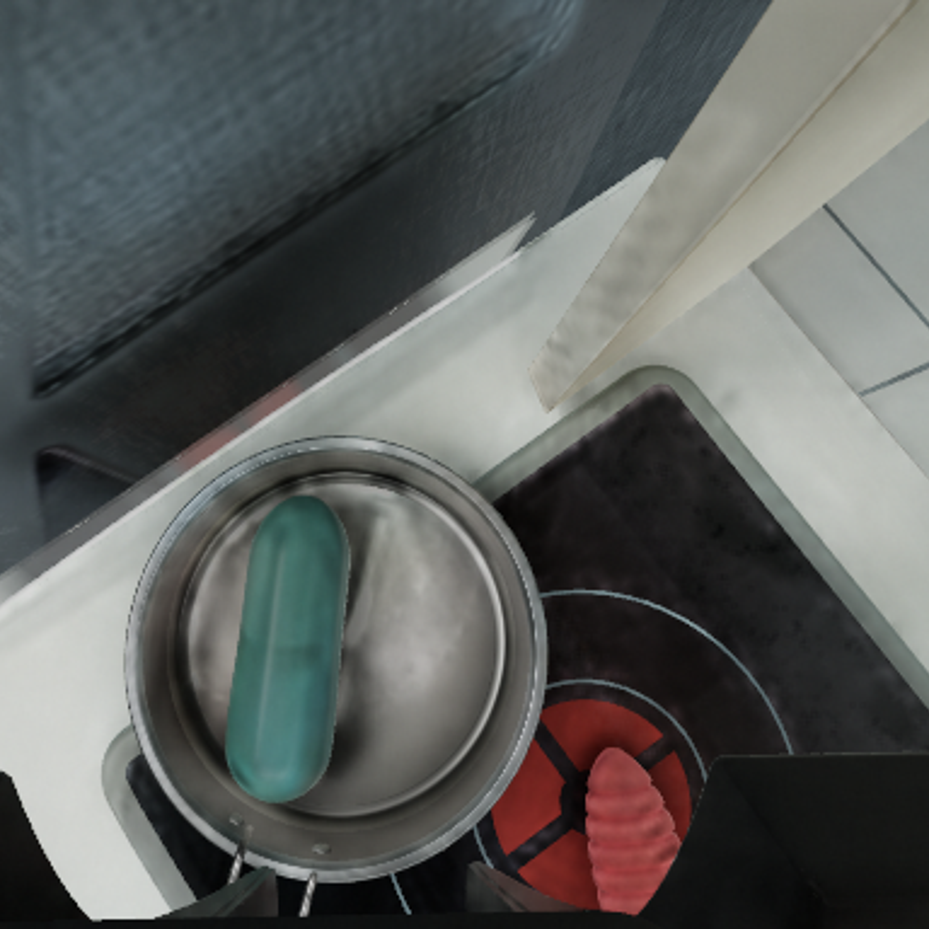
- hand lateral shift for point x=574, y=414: right: 5.8 centimeters
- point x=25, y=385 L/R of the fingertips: left
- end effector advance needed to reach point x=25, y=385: 15.9 centimeters
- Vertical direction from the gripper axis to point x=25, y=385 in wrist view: up
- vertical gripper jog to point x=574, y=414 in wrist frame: up: 7.1 centimeters
